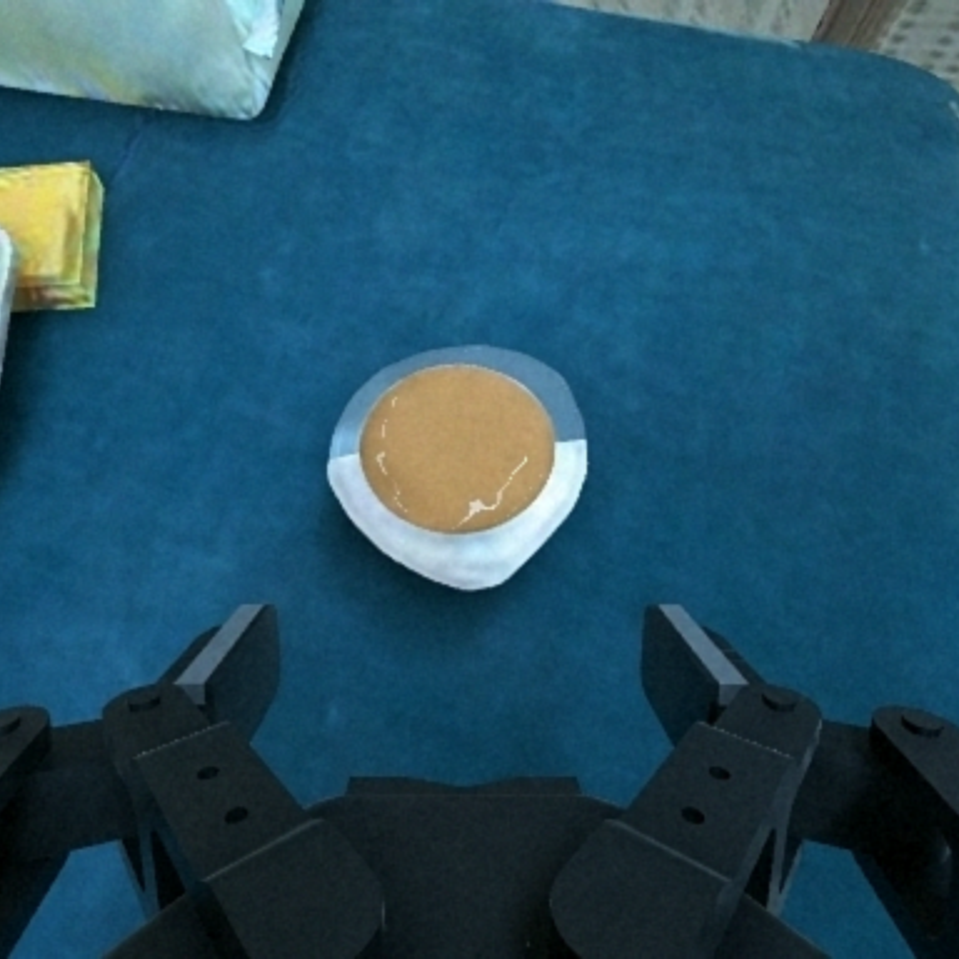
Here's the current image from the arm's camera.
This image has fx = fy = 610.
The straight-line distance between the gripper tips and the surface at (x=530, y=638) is eight centimetres.
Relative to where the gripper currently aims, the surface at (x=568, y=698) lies four centimetres to the right and five centimetres down.
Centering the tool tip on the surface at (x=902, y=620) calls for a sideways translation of seventeen centimetres to the right.
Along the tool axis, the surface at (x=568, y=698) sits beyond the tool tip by six centimetres.
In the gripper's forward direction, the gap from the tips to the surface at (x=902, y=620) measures seven centimetres.
